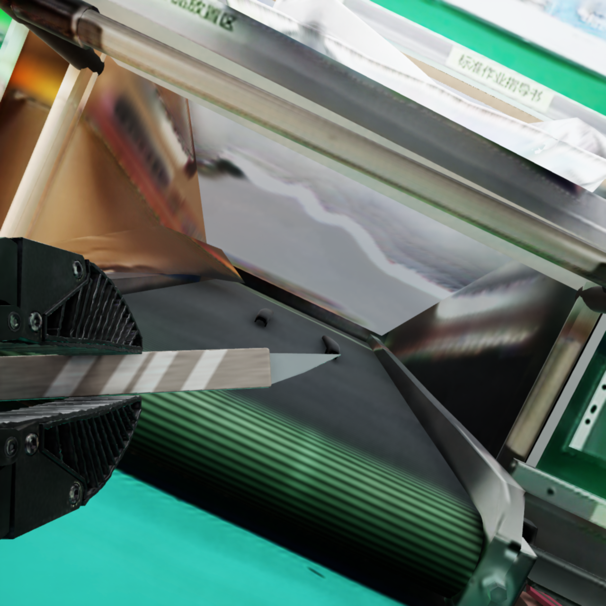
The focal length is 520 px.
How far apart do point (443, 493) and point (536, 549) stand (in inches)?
6.33

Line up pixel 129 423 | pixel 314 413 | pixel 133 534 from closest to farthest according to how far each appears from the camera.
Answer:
pixel 129 423 → pixel 133 534 → pixel 314 413

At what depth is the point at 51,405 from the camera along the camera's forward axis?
6.45 inches

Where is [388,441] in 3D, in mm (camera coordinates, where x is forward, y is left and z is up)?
(548, -91, -147)

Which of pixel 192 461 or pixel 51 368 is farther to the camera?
pixel 192 461

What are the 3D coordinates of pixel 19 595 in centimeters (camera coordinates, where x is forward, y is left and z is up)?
(26.8, 14.8, -15.2)

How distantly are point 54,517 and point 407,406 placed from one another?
2.340ft

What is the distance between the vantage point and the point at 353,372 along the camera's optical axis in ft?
2.890

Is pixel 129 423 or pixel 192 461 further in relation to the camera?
pixel 192 461

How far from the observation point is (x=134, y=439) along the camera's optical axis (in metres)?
0.416

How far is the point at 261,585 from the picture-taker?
0.366 metres

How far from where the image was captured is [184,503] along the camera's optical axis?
42.2cm

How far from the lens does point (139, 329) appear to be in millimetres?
526

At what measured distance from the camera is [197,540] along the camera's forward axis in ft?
1.254

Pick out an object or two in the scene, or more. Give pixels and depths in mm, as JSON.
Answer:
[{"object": "silver craft knife", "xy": [23, 374], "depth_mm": 179}, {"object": "white paper", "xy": [515, 136], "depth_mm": 372}]

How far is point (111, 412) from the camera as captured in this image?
16.1 centimetres

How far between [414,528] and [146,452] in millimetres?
228

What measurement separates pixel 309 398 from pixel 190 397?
177 mm
